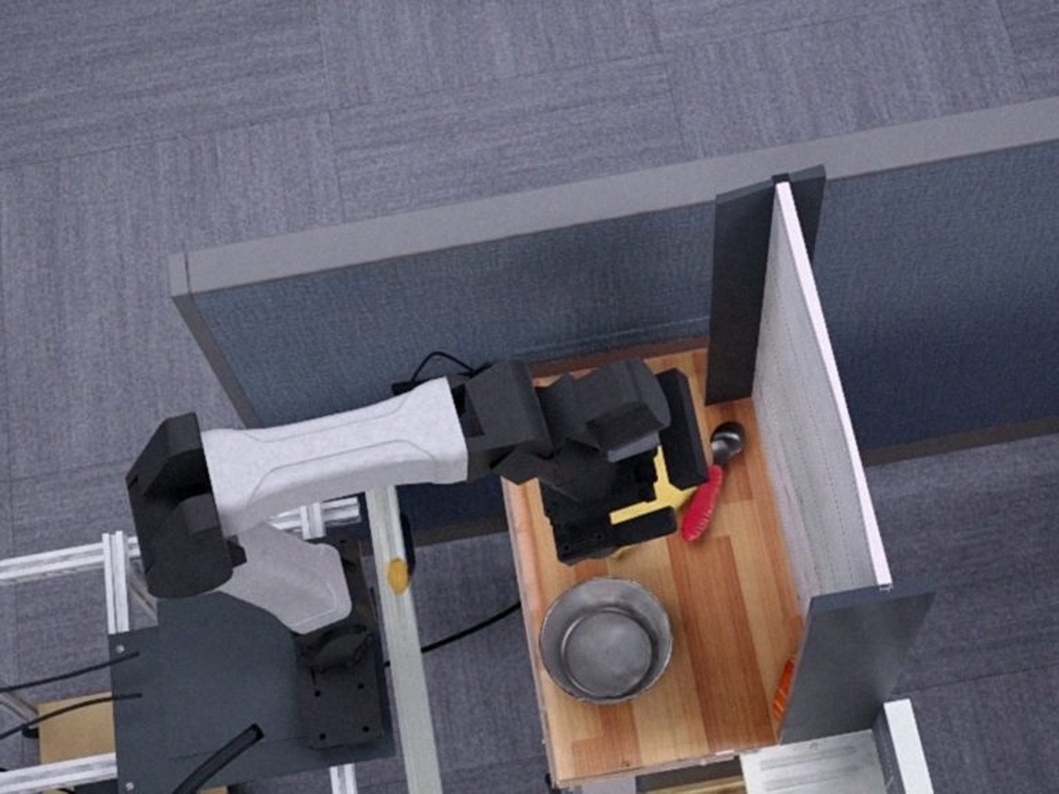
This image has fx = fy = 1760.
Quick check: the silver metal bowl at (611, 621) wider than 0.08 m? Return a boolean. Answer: True
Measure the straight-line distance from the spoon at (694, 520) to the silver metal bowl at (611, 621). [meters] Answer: The distance of the spoon at (694, 520) from the silver metal bowl at (611, 621) is about 0.12 m.
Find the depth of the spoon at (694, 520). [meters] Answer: From the lens, the spoon at (694, 520) is about 1.66 m away.
